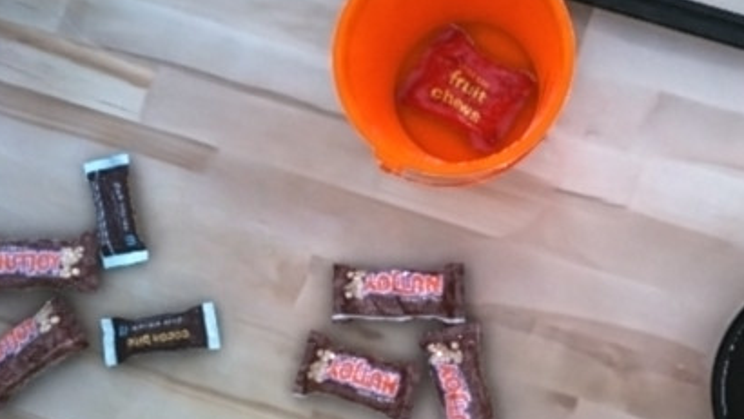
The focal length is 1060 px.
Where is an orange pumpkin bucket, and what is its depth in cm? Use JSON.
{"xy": [510, 29], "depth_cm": 76.0}
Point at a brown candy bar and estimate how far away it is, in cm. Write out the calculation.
Pixel: (374, 392)
Endpoints: (301, 362), (415, 394)
Span in pixels = sqrt((415 - 301)**2 + (394 - 362)**2) = 118 px
True span ~ 8.4 cm
Depth = focal length * true span / span in pixels = 1060 * 8.4 / 118 = 75.5 cm
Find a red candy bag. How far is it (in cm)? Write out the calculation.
Pixel: (456, 100)
Endpoints: (421, 61), (515, 117)
Span in pixels = sqrt((515 - 421)**2 + (117 - 61)**2) = 109 px
True span ~ 7.9 cm
Depth = focal length * true span / span in pixels = 1060 * 7.9 / 109 = 76.8 cm
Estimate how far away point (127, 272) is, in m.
0.780
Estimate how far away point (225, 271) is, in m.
0.774
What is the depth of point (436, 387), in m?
0.737
